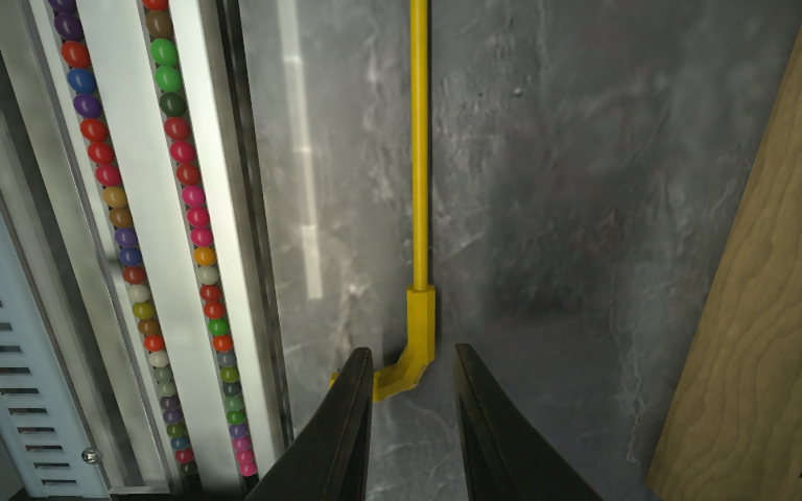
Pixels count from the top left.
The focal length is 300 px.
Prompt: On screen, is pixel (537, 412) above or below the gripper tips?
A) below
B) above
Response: A)

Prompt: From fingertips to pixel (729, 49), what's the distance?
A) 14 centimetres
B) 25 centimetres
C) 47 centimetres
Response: A)

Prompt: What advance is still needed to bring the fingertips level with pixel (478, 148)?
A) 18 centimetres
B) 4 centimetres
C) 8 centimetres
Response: B)

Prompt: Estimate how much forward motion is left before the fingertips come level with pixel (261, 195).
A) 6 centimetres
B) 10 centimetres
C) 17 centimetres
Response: A)

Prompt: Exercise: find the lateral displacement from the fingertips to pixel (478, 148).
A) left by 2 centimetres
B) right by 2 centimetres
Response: B)

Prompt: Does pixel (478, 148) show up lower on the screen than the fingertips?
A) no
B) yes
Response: A)

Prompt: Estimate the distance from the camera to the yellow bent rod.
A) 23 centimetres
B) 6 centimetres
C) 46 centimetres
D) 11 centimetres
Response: D)

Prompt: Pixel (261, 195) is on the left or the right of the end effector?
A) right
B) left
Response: B)

